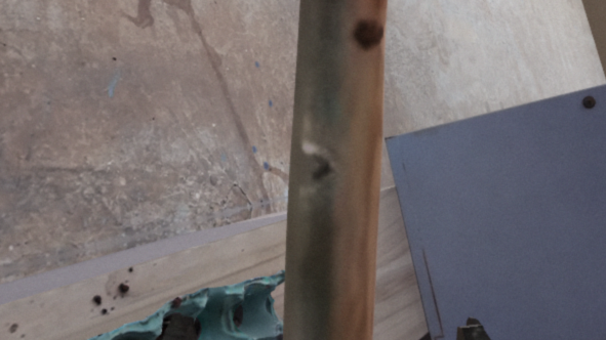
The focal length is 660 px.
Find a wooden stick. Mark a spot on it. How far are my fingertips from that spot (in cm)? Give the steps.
Where the fingertips would meet: at (325, 320), depth ≈ 11.1 cm
Wooden stick: at (352, 40), depth ≈ 13.7 cm
Ahead = object depth − fingertip depth = 13.7 − 11.1 = 2.6 cm
Right of the fingertips ≈ 0.6 cm
Down from the fingertips ≈ -4.9 cm
Distance = √(ahead² + right² + down²) = √(2.6² + 0.6² + (-4.9)²) = 5.6 cm
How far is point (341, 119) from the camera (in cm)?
13.6
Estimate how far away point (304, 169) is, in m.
0.14
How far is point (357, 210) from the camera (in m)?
0.14
